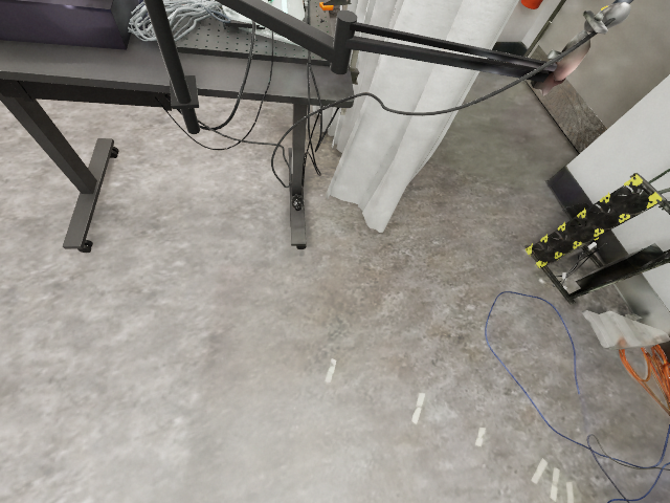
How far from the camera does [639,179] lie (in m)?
1.25

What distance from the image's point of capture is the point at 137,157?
1.71 meters

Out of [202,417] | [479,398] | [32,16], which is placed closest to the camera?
[32,16]

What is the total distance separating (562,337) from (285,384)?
1344 mm

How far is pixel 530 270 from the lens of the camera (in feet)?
5.69

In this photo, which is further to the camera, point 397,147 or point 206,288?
point 206,288

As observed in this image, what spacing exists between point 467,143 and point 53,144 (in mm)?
2137

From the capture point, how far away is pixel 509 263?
173.6 centimetres

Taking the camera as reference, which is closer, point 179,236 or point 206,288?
point 206,288

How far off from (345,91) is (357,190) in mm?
777

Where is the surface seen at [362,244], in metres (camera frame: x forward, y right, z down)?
(1.663, 0.142, -0.035)

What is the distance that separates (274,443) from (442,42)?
1330 mm

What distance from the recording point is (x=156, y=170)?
1691 millimetres

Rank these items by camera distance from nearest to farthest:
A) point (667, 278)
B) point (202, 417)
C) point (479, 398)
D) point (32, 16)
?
point (32, 16), point (202, 417), point (479, 398), point (667, 278)

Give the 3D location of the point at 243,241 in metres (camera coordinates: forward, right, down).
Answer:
(1.578, -0.445, -0.048)

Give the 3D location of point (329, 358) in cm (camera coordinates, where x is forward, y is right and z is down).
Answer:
(138.9, -2.5, 45.9)

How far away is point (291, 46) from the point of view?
0.90 meters

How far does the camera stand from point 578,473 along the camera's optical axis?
4.344 ft

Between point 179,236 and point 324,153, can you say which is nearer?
point 179,236

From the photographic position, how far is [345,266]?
1594 millimetres

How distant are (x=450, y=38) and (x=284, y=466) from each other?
4.853 feet

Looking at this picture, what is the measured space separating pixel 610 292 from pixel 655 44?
4.405 feet

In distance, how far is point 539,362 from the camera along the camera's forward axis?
151.3 cm
